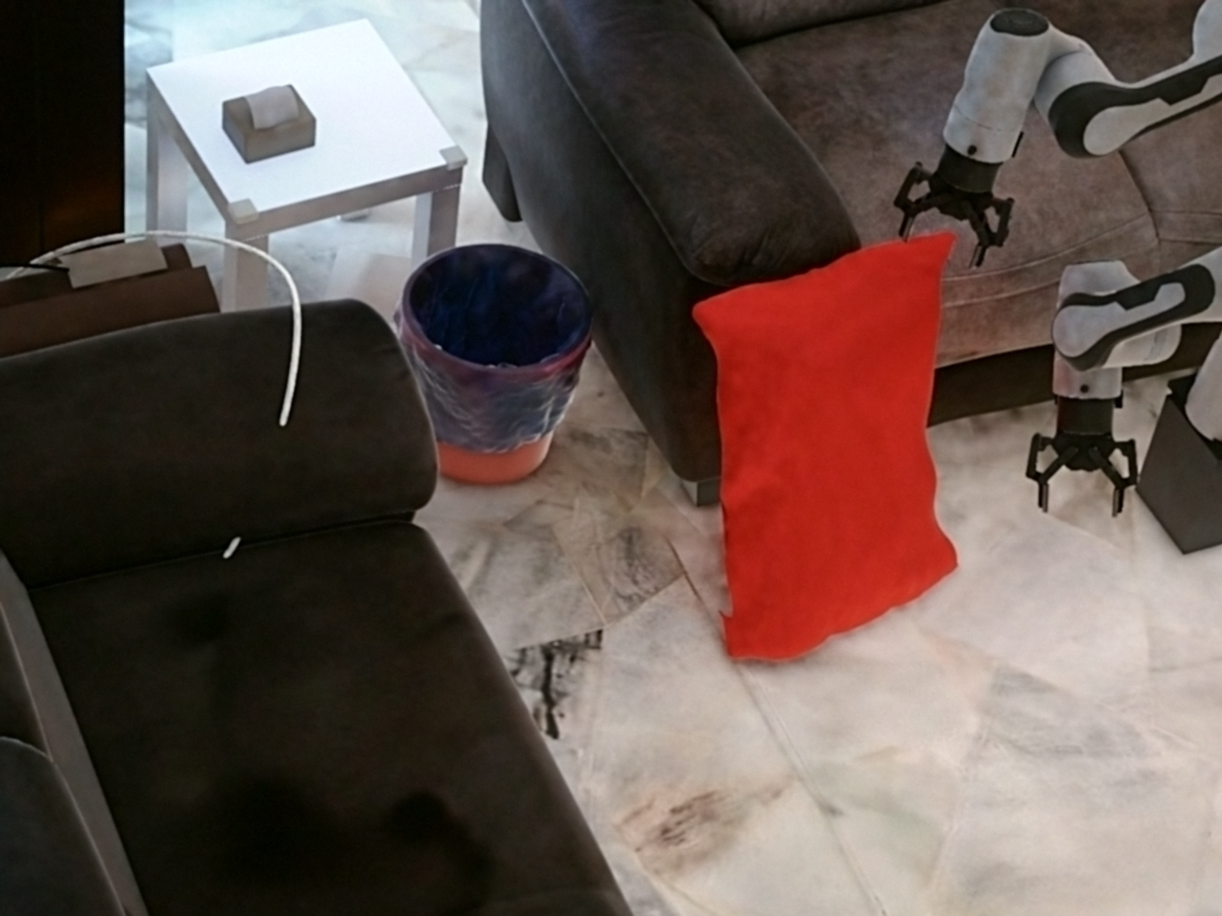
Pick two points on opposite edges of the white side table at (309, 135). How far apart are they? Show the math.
Actual size ≈ 47.2 cm
Edge pixels: (146, 115), (467, 156)
Size in the image = √((467 - 146)² + (156 - 115)²) = 324 px
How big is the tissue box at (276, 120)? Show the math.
Actual size ≈ 12.4 cm
Edge pixels: (225, 134), (311, 111)
Size in the image = √((311 - 225)² + (134 - 111)²) = 89 px
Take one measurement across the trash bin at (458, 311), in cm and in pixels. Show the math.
Actual size ≈ 32.8 cm
Edge pixels: (470, 244), (539, 464)
Size in the image = √((539 - 470)² + (464 - 244)²) = 231 px
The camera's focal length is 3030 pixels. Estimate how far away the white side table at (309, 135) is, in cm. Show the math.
Distance = focal length × actual size / size in the image = 3030 × 47.2 / 324 = 441.4 cm
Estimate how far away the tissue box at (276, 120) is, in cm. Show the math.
Distance = focal length × actual size / size in the image = 3030 × 12.4 / 89 = 422.2 cm
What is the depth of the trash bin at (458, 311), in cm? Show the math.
Distance = focal length × actual size / size in the image = 3030 × 32.8 / 231 = 430.2 cm
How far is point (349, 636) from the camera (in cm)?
348.8
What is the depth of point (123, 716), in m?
3.363
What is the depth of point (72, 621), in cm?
344.7
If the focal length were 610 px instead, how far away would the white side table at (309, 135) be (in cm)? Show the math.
Distance = focal length × actual size / size in the image = 610 × 47.2 / 324 = 88.9 cm
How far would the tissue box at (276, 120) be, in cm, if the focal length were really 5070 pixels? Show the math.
Distance = focal length × actual size / size in the image = 5070 × 12.4 / 89 = 706.4 cm
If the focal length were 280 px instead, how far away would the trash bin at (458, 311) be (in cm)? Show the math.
Distance = focal length × actual size / size in the image = 280 × 32.8 / 231 = 39.8 cm
